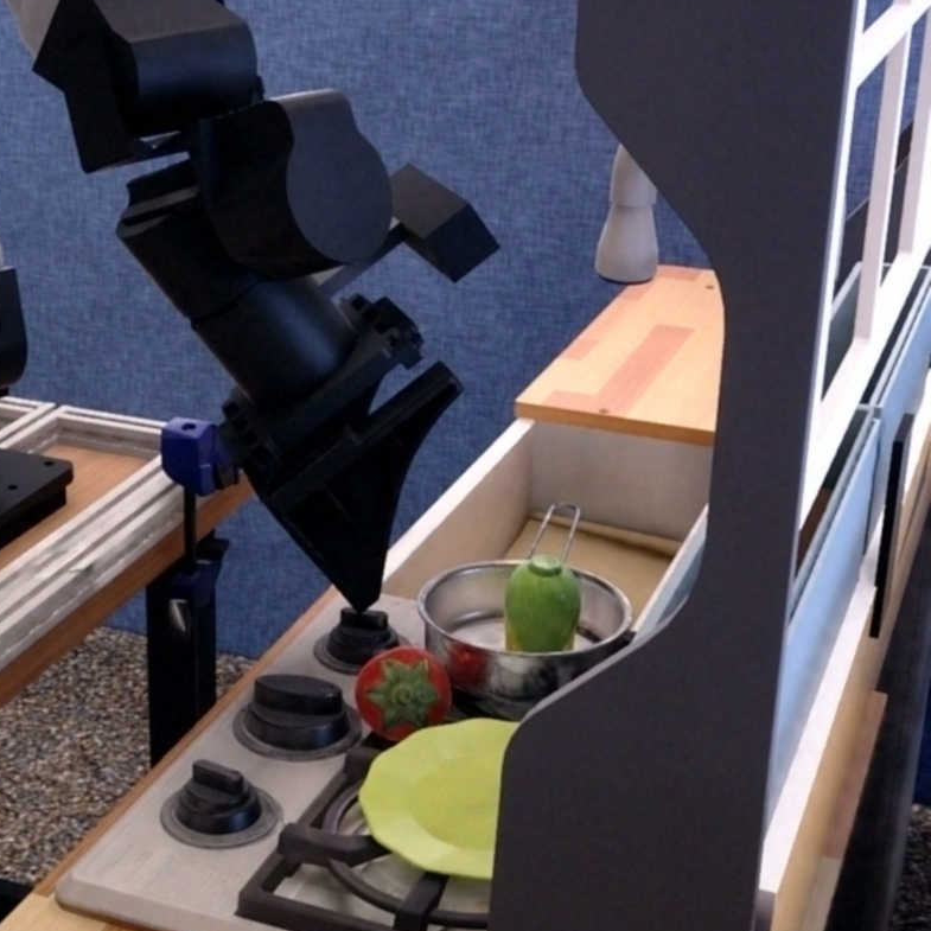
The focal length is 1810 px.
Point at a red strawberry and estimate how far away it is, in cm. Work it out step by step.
Location: (413, 675)
Edges: (358, 711), (446, 673)
Apparent size = √((446 − 358)² + (711 − 673)²) = 96 px
Physical size ≈ 4.1 cm
Depth = focal length × physical size / apparent size = 1810 × 4.1 / 96 = 77.3 cm
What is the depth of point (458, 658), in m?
0.801
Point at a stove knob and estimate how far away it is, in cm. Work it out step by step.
Location: (311, 722)
Edges: (246, 707), (349, 717)
Apparent size = √((349 − 246)² + (717 − 707)²) = 103 px
Physical size ≈ 4.6 cm
Depth = focal length × physical size / apparent size = 1810 × 4.6 / 103 = 80.8 cm
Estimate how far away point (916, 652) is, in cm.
126.8
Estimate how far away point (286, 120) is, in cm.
70.5
